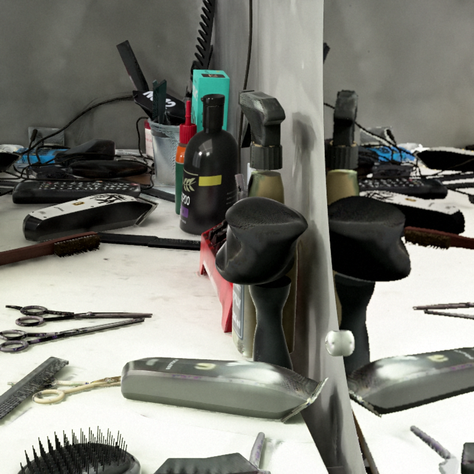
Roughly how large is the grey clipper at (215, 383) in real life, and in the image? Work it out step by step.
Actual span ~ 17.2 cm
Opposite edges: (122, 369), (315, 398)
Span in the image = sqrt((315 - 122)**2 + (398 - 369)**2) = 195 px
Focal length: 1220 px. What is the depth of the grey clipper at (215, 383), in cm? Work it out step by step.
Distance = focal length * actual span / span in the image = 1220 * 17.2 / 195 = 107.6 cm
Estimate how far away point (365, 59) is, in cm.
88.5
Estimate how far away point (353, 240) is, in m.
0.935
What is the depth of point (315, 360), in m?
1.154
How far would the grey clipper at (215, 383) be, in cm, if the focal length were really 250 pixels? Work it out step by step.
Distance = focal length * actual span / span in the image = 250 * 17.2 / 195 = 22.1 cm
